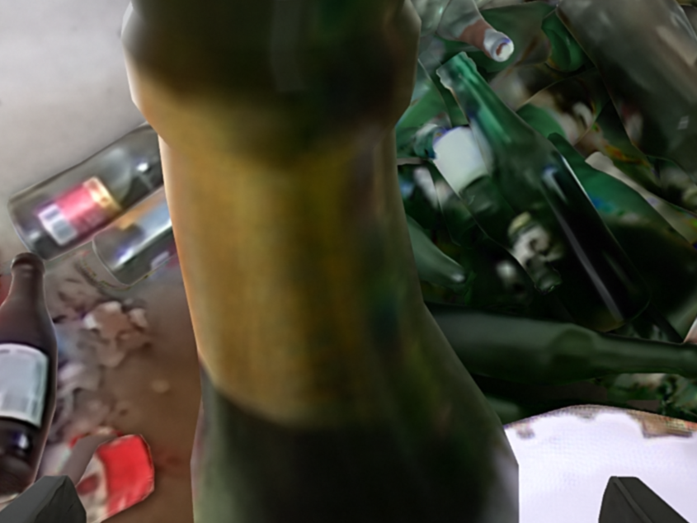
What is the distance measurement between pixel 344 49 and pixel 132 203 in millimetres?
746

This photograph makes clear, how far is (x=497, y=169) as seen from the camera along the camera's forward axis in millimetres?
637

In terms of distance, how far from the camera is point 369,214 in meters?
0.084

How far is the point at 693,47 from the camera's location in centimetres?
67.8

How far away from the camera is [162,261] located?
766 mm

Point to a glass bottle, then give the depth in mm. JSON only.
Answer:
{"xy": [350, 481], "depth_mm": 107}

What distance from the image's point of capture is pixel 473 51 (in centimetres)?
77.9

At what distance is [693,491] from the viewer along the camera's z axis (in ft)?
1.047

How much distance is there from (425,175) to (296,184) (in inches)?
26.06

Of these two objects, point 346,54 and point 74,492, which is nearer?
point 346,54

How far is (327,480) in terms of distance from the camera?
107 millimetres

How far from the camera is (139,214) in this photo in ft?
2.460

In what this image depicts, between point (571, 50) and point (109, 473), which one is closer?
point (109, 473)

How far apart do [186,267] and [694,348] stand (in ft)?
1.768

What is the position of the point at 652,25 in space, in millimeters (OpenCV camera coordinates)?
(265, -205, 676)

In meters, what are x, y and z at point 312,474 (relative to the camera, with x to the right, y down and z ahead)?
(-0.005, 0.029, 0.106)

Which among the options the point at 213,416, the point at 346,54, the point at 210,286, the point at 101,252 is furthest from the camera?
the point at 101,252
